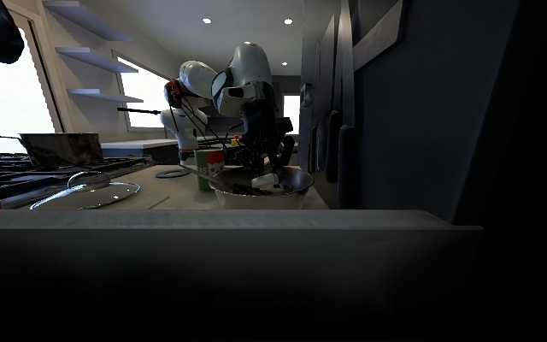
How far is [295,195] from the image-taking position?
0.247m

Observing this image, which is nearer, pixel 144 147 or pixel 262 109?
pixel 262 109

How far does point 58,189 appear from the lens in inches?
16.36

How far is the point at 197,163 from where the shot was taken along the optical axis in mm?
419

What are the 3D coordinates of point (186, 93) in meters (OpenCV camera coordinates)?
(-0.348, -0.310, 0.650)

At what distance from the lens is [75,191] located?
0.355 metres

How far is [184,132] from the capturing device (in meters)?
0.969

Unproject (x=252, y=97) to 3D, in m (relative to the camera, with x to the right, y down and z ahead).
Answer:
(-0.043, -0.152, 0.333)

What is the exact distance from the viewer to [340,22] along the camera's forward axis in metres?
0.267

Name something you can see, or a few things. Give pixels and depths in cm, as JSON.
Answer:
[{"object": "pot", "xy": [40, 146], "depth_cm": 47.9}, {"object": "kitchen knife", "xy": [330, 165], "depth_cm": 30.0}, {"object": "white kitchen gadget", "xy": [261, 180], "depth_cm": 27.0}, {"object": "glass lid", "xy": [79, 193], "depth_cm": 35.2}]

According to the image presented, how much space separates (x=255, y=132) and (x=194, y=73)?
383mm

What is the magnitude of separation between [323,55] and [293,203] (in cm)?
32.3

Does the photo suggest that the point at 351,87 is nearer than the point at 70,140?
Yes

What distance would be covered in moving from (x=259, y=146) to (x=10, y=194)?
0.526 meters

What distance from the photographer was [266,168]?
0.406 m

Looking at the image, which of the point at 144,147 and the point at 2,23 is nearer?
the point at 2,23

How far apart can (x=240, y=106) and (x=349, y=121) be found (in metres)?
0.229

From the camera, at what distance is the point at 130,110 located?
1242 millimetres
